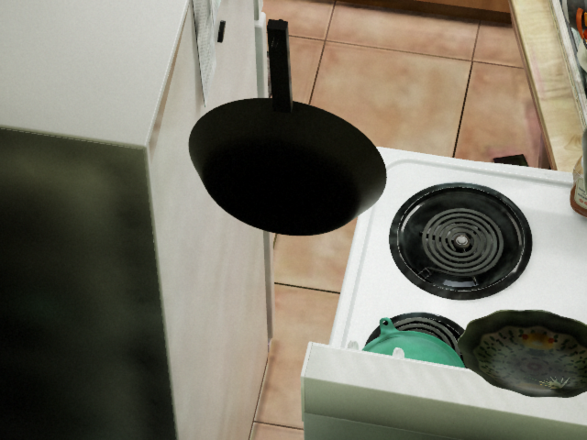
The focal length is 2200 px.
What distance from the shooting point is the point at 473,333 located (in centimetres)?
309.7

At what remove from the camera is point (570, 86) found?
4.21m

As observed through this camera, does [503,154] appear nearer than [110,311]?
No

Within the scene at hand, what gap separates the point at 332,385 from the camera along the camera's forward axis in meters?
3.37

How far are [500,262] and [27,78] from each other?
42.23 inches

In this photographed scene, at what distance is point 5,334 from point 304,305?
1391 millimetres

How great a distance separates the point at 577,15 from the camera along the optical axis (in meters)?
3.58

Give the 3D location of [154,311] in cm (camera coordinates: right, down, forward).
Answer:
(-21.0, 13.8, 332.9)

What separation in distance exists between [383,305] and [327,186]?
89.5cm

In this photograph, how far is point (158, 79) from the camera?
3065 mm

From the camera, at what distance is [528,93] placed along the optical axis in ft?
16.75

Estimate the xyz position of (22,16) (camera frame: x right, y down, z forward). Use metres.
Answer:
(-0.385, -0.289, 3.134)

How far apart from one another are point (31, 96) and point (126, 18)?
188 millimetres

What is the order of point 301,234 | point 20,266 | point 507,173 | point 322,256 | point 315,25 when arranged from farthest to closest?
point 315,25 > point 322,256 > point 507,173 > point 20,266 > point 301,234

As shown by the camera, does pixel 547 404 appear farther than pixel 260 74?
No

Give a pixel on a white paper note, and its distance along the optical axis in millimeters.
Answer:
(206, 65), 3331 millimeters

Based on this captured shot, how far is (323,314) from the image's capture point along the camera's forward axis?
4.76 meters

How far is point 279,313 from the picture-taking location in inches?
187.55
